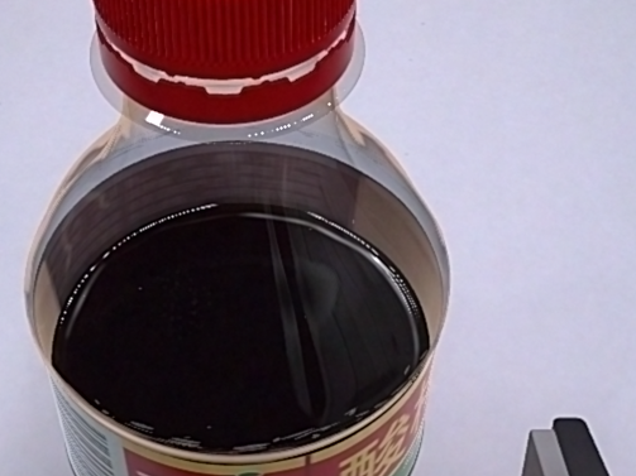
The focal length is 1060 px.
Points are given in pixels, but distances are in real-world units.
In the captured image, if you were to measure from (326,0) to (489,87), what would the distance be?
23.6cm

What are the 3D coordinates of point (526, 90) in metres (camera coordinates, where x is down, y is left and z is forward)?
(-0.047, -0.066, 0.338)

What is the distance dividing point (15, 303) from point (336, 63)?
183 mm

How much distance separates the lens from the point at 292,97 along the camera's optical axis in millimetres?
115

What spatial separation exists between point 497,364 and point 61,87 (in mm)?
163

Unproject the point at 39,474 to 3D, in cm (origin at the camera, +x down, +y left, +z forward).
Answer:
(5.5, 6.5, 24.4)

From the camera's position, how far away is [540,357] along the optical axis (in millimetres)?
270

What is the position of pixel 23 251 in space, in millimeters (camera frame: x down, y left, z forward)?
(4, 81, 288)

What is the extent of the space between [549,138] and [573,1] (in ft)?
0.23

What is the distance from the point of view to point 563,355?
0.889ft

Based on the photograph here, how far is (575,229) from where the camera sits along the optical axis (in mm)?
299

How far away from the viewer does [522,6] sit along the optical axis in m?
0.37

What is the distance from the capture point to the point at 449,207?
0.30 meters

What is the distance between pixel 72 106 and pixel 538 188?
14.4 centimetres

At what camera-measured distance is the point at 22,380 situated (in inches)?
10.26

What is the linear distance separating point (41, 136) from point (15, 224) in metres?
0.04

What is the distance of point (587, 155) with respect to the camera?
0.32 metres

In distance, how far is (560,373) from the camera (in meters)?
0.27
